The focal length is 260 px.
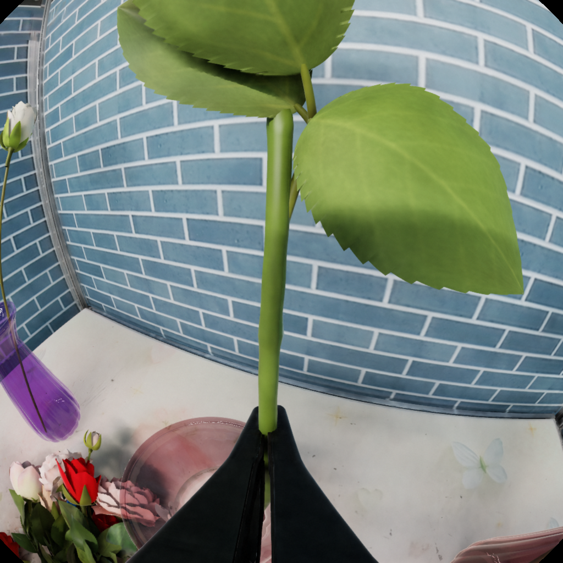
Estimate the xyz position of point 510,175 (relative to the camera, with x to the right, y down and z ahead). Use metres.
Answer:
(0.234, -0.108, 0.181)

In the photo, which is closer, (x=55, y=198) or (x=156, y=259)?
(x=156, y=259)

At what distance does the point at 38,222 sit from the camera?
1.413 ft

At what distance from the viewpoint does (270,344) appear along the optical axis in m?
0.064

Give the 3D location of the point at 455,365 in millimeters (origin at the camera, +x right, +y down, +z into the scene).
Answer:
(256, 123, 314)

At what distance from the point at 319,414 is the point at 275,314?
356 mm

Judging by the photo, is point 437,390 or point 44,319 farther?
point 44,319

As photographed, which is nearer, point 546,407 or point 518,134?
point 518,134

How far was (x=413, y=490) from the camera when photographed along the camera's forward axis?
0.235 meters

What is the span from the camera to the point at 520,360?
0.886 ft

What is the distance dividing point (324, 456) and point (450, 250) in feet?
1.176

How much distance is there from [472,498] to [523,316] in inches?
10.21

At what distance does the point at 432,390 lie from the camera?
351 mm

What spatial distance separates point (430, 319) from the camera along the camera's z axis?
0.295 m

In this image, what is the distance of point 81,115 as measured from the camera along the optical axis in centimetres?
31.1

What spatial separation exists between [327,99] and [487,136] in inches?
6.51

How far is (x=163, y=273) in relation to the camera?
0.419 m
